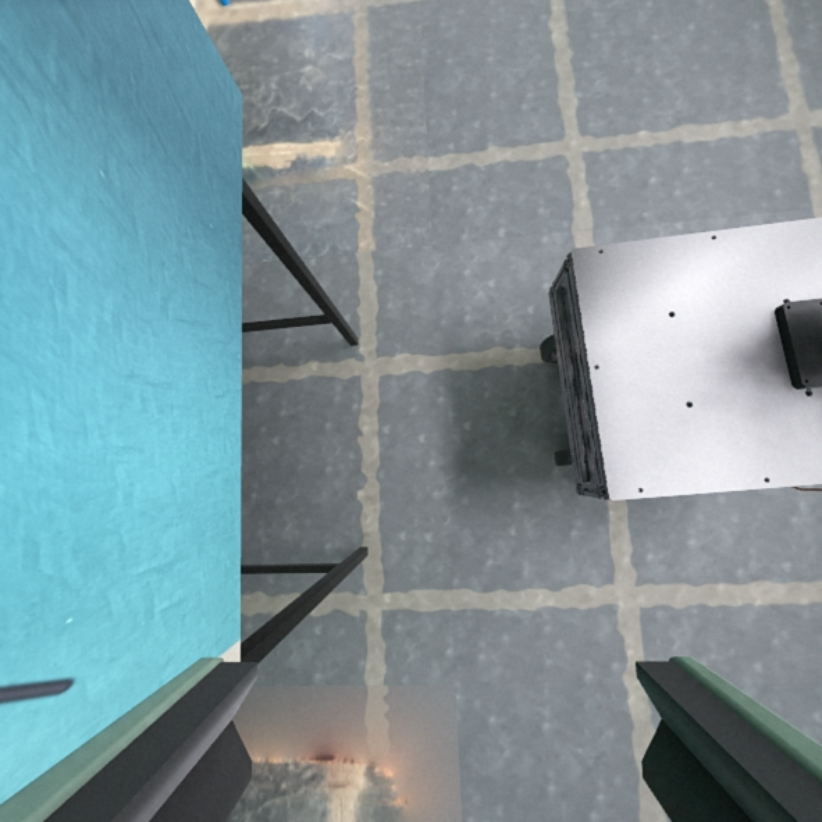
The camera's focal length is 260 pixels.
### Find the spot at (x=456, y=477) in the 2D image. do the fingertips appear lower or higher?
Lower.

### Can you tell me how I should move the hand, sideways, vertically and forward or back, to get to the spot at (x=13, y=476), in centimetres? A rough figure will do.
Left by 25 centimeters, up by 4 centimeters, forward by 9 centimeters.

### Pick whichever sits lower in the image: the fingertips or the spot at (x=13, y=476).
The fingertips.

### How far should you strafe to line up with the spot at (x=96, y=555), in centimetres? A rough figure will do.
Left by 24 centimeters.

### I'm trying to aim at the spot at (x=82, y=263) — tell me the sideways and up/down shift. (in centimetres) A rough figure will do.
Left by 26 centimeters, up by 20 centimeters.

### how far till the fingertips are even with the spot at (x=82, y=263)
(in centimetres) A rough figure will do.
11 centimeters.

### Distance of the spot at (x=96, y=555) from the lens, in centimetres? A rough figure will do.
19 centimeters.

